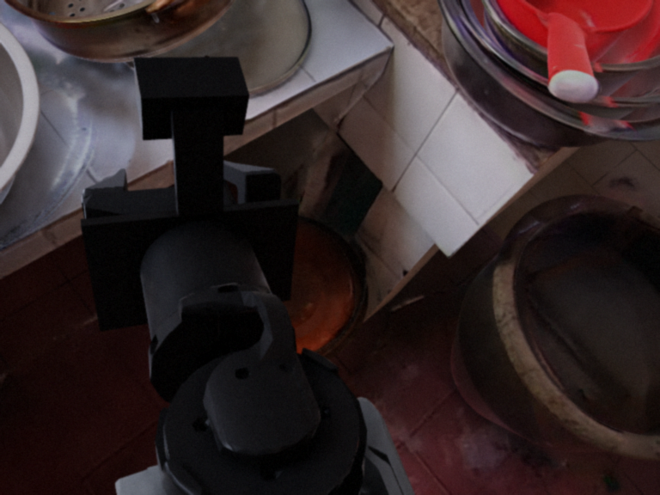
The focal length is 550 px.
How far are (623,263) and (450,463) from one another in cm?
61.2

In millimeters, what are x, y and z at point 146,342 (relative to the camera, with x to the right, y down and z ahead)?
(-430, 223, 1290)

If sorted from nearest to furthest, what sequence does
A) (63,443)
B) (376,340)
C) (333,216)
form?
1. (63,443)
2. (376,340)
3. (333,216)

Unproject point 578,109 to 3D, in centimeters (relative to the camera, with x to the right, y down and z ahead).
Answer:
(27.8, -15.4, 61.4)

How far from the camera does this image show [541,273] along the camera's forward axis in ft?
3.77

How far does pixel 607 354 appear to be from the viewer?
3.616 ft

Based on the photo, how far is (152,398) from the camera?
124.2 centimetres

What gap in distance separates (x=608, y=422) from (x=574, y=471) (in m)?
0.42

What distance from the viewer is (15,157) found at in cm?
48.5

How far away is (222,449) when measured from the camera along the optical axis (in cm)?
16.1

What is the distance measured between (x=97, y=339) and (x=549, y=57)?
1.13 metres

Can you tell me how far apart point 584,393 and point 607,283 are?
0.845 feet

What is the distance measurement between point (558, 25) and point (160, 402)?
42.75 inches

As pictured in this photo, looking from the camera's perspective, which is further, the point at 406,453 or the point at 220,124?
the point at 406,453

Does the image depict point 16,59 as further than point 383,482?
Yes

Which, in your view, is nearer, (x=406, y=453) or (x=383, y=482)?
(x=383, y=482)

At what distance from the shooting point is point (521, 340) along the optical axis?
95.5cm

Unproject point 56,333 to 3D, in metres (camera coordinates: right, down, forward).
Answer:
(-0.625, 0.195, 1.256)

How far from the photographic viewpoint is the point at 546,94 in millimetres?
605

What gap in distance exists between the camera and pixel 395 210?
3.356ft

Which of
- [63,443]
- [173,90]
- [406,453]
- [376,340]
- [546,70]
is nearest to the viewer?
[173,90]

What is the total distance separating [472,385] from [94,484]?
32.35 inches

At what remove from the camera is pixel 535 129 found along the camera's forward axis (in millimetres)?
639
